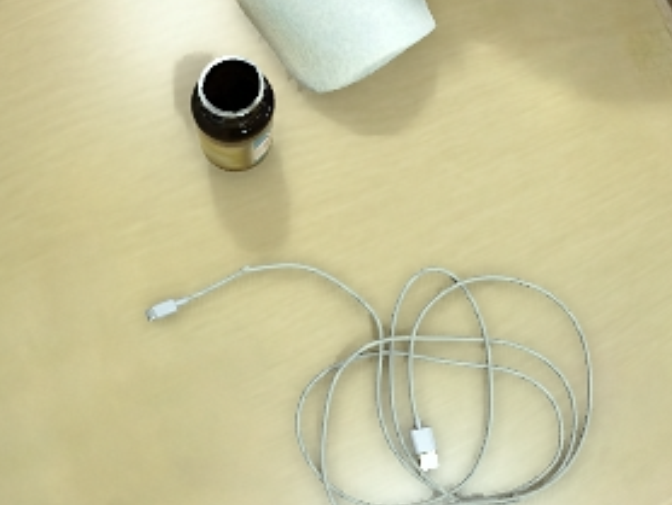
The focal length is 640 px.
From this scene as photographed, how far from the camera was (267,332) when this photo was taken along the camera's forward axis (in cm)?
39.6

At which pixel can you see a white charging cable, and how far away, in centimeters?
(424, 450), 38.7 centimeters

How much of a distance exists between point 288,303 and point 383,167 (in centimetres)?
10.8

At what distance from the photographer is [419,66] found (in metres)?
0.434

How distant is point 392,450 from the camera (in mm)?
390

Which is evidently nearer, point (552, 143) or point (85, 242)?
point (85, 242)

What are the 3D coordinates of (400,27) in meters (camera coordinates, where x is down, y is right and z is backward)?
(-0.139, 0.038, -0.381)

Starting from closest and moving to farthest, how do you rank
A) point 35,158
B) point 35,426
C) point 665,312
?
point 35,426, point 35,158, point 665,312

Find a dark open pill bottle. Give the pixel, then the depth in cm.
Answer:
(238, 90), 38.6 cm

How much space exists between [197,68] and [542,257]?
26.7 centimetres

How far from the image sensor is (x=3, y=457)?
36.4 cm

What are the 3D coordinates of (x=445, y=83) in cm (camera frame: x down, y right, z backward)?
(-11.8, 7.6, -43.4)

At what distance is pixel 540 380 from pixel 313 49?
0.864 feet

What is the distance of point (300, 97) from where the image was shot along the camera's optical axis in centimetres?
42.1

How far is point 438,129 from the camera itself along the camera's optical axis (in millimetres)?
428

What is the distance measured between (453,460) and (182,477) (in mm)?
170

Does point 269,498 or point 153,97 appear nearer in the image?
point 269,498

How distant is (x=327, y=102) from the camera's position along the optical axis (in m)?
0.422

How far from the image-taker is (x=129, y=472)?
37.3 cm
